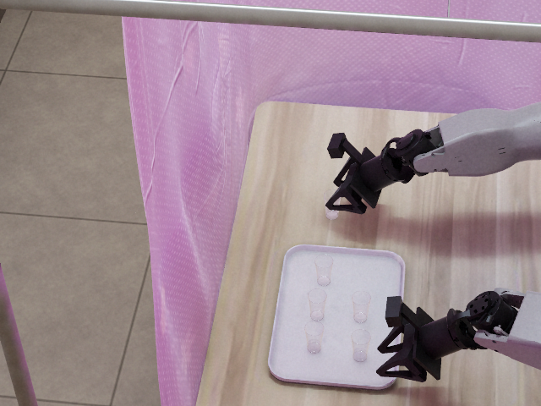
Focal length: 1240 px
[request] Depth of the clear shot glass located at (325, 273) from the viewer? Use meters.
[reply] 2.20 m
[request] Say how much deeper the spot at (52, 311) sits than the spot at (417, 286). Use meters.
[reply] 0.94 m
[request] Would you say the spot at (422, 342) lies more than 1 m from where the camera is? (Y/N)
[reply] Y
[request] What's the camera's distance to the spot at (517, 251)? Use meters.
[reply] 2.29 m
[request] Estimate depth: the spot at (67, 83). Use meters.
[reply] 3.80 m
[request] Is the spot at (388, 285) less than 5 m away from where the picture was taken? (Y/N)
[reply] Y
